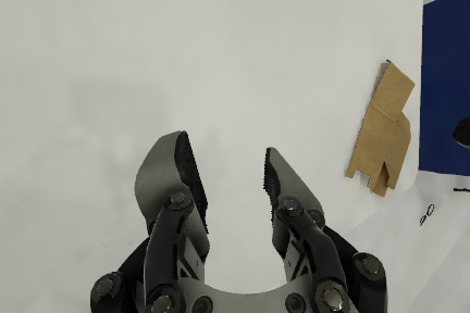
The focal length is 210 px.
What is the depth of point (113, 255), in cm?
19.6
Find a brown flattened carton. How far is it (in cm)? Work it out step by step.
Pixel: (382, 148)
Edge pixels: (367, 187), (405, 74)
Span in pixels = sqrt((405 - 367)**2 + (187 - 74)**2) = 119 px
Physical span ~ 22.0 cm
Depth = focal length * physical span / span in pixels = 210 * 22.0 / 119 = 38.8 cm
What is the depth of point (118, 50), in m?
0.18
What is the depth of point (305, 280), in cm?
6.4
